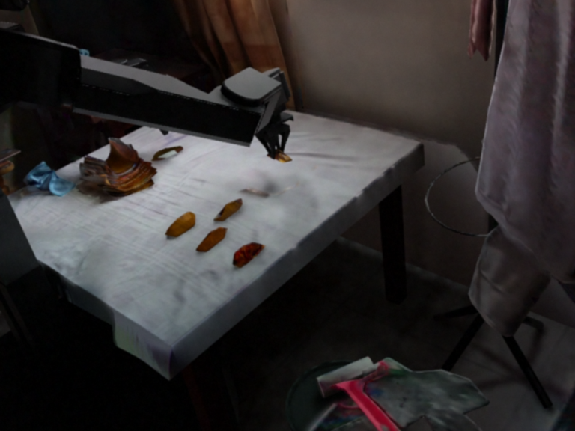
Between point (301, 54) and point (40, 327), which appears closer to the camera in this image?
point (40, 327)

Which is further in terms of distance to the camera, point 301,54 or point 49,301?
point 301,54

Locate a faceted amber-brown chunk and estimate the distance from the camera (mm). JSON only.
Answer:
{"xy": [189, 218], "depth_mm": 1379}

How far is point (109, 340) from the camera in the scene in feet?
4.980

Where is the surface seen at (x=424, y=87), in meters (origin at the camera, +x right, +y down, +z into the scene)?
(0.374, -0.350, 1.600)

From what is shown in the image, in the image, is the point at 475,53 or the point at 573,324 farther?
the point at 573,324

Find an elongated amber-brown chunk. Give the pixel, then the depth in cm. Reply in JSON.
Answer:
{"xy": [250, 252], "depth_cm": 123.6}

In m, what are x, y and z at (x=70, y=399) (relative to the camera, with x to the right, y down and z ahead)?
(-0.503, 0.426, 1.362)

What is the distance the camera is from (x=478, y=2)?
117.9 cm

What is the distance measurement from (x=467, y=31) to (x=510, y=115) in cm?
48.5

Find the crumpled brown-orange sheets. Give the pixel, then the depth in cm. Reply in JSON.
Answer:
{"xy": [117, 164], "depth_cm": 166.8}

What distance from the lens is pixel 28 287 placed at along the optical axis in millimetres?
1209

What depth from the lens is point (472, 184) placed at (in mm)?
1646

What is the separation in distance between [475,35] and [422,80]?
376mm

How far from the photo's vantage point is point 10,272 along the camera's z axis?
1.174 metres

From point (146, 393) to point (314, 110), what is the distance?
1057mm

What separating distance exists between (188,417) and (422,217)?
94.1 cm

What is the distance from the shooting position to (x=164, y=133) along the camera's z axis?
166.2 centimetres

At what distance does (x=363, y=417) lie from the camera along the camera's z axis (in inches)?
43.45

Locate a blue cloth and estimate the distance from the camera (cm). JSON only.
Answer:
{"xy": [46, 181], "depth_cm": 165.7}

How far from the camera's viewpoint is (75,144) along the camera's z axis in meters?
2.322
